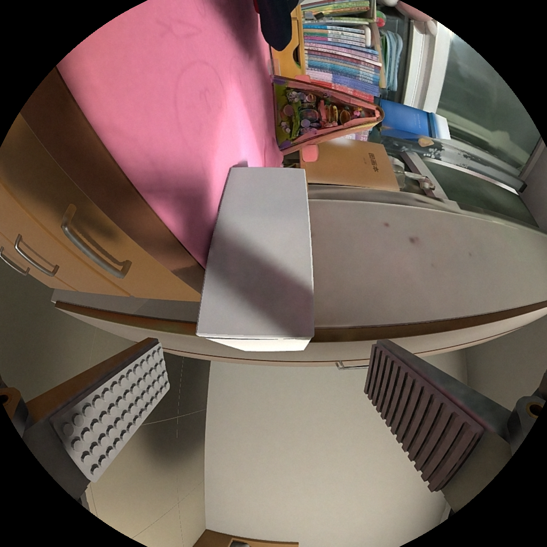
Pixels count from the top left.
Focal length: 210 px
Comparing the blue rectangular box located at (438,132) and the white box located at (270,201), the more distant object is the blue rectangular box.
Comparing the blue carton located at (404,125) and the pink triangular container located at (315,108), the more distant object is the blue carton.
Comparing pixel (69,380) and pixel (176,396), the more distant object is pixel (176,396).
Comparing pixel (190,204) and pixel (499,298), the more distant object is pixel (499,298).
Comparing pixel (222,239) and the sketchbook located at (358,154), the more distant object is the sketchbook located at (358,154).
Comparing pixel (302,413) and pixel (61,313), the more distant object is pixel (302,413).
